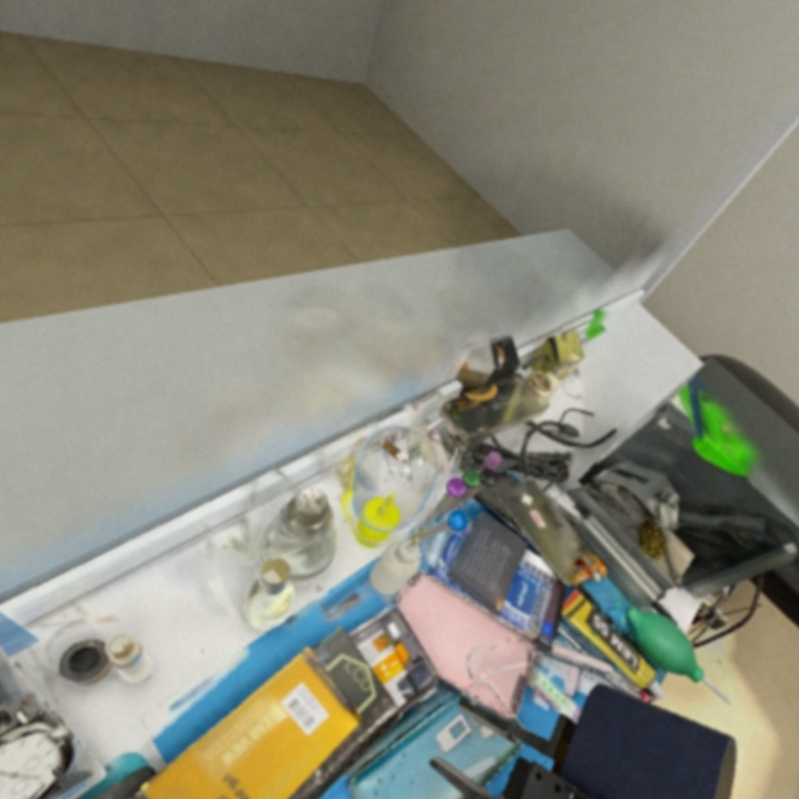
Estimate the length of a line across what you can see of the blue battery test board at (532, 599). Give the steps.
Actual size: about 6.5 cm
Endpoints: (510, 588), (560, 613)
Size in pixels = sqrt((560 - 510)^2 + (613 - 588)^2) = 56 px
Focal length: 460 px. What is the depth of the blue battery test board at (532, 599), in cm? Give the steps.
Distance = focal length * actual size / size in pixels = 460 * 6.5 / 56 = 53.4 cm
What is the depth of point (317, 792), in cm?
33.7
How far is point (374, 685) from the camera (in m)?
0.39
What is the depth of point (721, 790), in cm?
25.4
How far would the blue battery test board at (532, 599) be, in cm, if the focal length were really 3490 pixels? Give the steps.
Distance = focal length * actual size / size in pixels = 3490 * 6.5 / 56 = 405.1 cm
